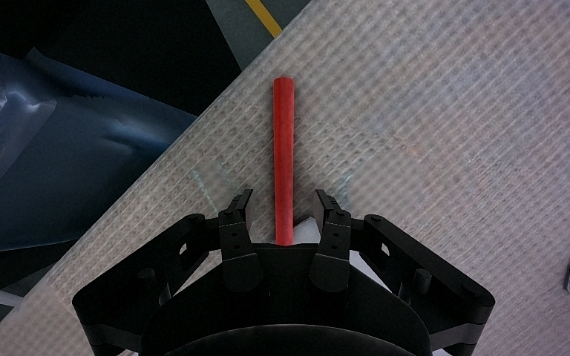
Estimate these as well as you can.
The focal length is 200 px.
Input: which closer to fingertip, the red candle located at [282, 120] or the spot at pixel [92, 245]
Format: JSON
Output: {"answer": "red candle located at [282, 120]"}
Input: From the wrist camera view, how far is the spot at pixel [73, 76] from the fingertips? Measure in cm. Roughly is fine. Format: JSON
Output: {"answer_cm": 34}
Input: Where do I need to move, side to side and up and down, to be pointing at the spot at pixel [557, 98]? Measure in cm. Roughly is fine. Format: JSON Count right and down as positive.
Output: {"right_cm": 23, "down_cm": -8}
